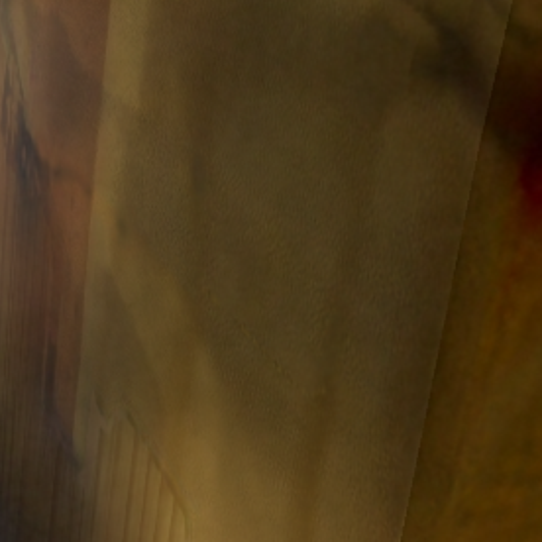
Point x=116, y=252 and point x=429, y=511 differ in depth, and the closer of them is point x=429, y=511.
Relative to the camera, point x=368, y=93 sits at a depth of 10 centimeters.
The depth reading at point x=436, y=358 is 9 centimeters.
